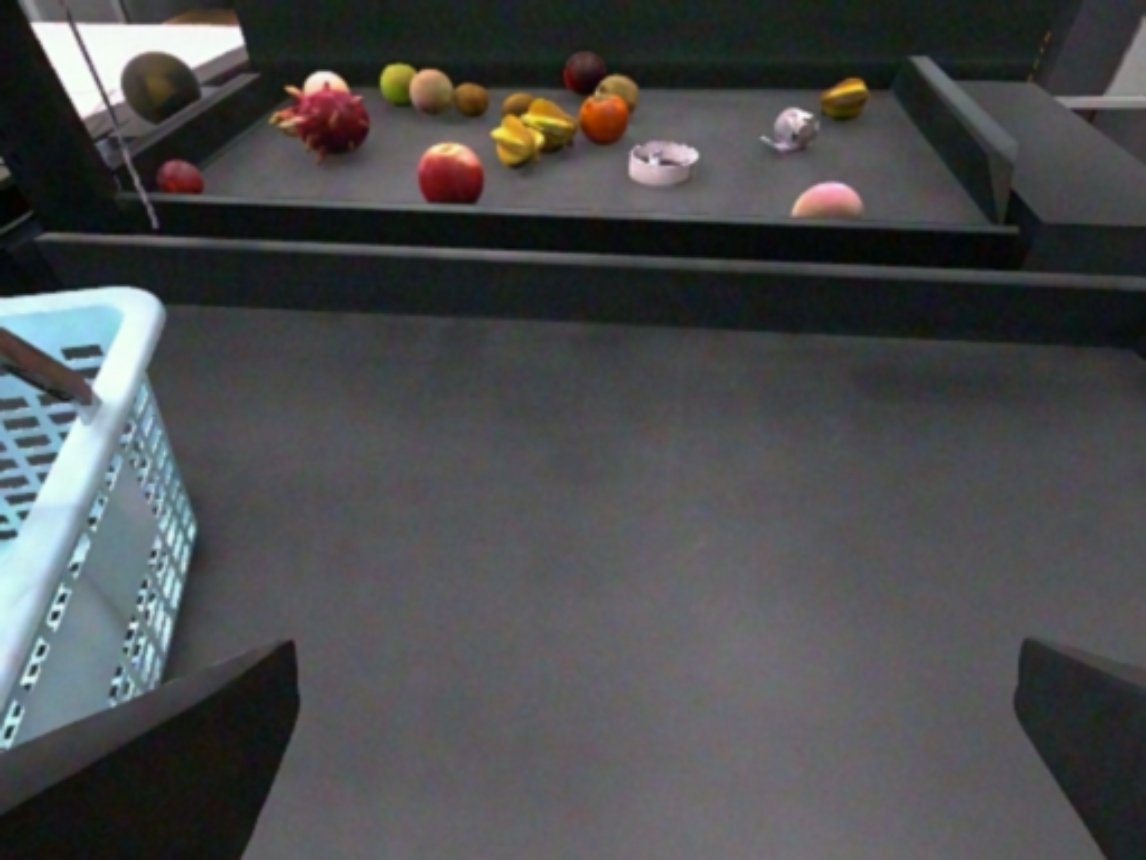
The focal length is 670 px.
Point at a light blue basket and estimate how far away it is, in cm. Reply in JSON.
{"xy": [95, 646], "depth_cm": 35.5}
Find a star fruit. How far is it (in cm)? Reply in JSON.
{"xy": [562, 135], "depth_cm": 96.9}
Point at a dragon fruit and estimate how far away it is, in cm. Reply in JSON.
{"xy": [327, 124], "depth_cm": 93.8}
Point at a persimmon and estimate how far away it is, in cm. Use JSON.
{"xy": [609, 113], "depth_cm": 98.4}
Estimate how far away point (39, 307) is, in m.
0.426
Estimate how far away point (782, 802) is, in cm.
39.4
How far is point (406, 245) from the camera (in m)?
0.750
